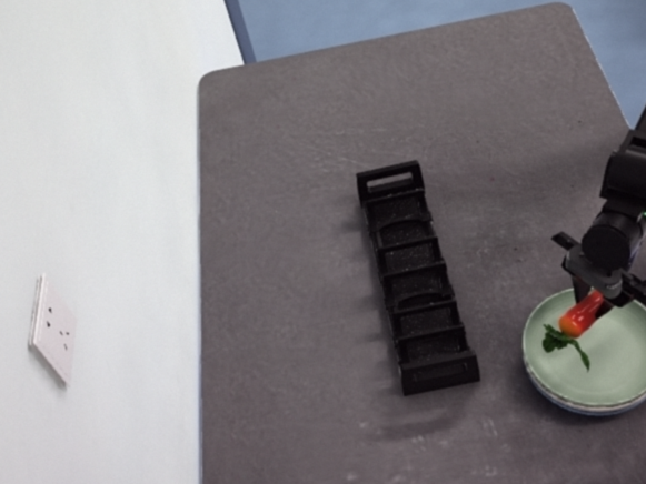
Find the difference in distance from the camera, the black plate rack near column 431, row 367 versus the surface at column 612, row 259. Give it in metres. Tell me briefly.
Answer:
Depth difference is 0.19 m.
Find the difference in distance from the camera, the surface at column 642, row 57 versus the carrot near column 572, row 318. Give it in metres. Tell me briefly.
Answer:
Depth difference is 1.53 m.
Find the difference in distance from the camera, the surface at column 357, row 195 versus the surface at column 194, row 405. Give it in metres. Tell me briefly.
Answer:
Depth difference is 0.23 m.
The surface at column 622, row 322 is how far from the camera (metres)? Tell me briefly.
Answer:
Looks like 1.34 m.
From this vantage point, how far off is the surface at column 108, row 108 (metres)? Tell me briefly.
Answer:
1.22 m or so.
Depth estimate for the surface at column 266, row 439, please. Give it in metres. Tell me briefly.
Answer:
About 1.36 m from the camera.
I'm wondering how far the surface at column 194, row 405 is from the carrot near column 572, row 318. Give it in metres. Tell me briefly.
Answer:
Around 0.60 m, point to point.
